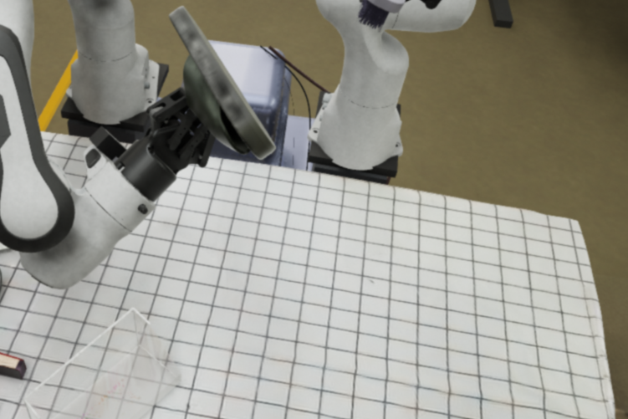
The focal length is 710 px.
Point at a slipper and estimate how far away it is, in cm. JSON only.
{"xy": [206, 99], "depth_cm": 82.5}
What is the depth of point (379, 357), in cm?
110.5
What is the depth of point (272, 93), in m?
1.468
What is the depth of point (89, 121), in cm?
142.3
